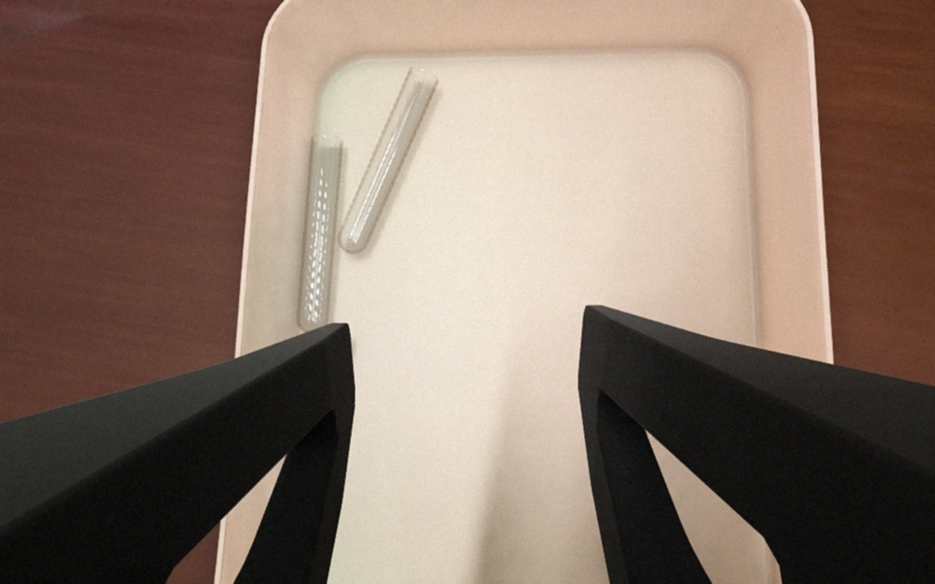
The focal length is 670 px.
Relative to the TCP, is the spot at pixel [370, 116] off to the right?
Nope
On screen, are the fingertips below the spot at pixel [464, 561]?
Nope
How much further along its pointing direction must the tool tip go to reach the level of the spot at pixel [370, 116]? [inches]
7.0 inches
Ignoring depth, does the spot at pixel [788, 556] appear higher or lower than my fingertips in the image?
Lower
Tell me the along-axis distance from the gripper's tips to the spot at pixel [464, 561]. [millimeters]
77 millimeters
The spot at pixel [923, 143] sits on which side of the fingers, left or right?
Right
